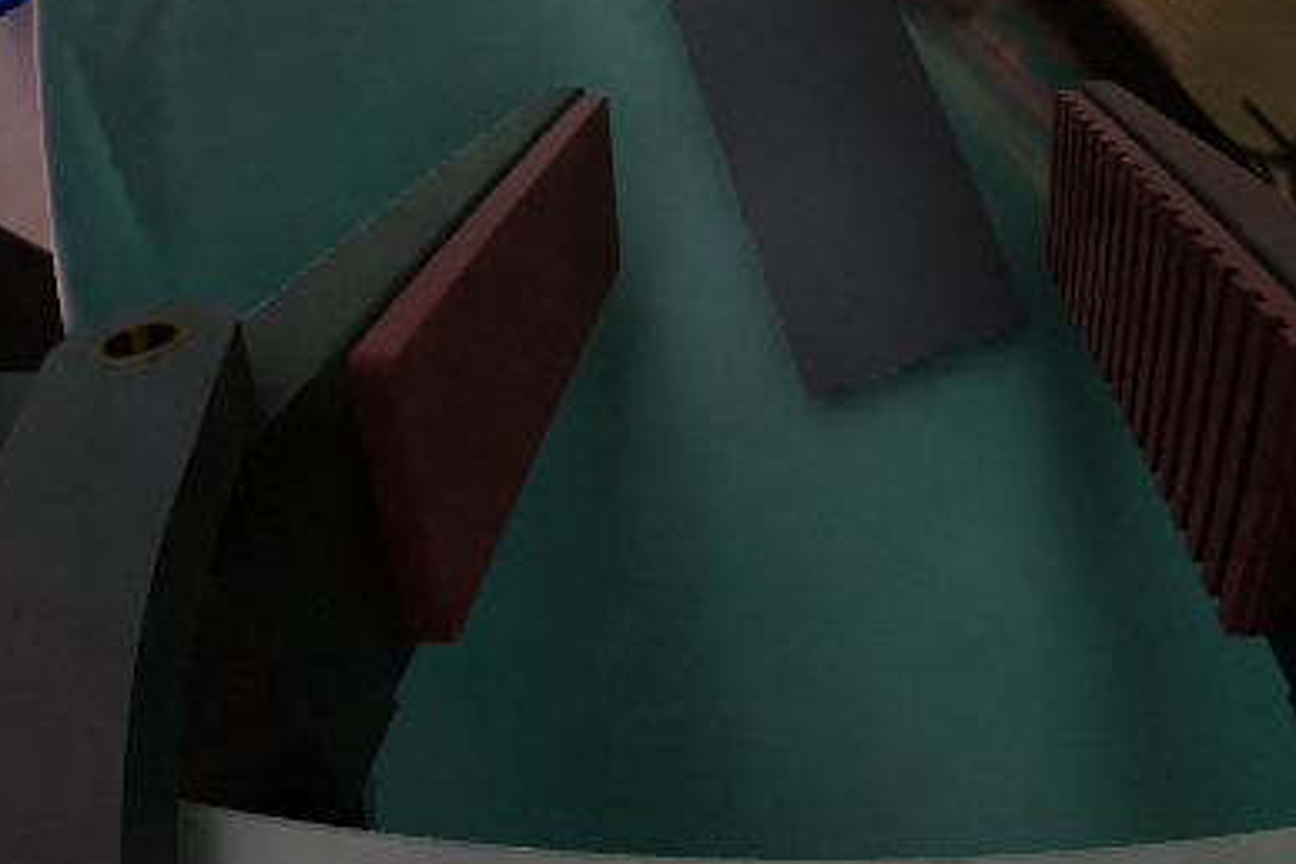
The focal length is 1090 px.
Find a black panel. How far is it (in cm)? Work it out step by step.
Pixel: (838, 249)
Edge pixels: (713, 125), (919, 53)
Apparent span = √((919 - 713)² + (125 - 53)²) = 218 px
Physical span ≈ 3.1 cm
Depth = focal length · physical span / apparent span = 1090 · 3.1 / 218 = 15.5 cm
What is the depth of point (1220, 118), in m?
0.125
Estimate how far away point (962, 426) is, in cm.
14.0
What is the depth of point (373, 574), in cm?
6.1
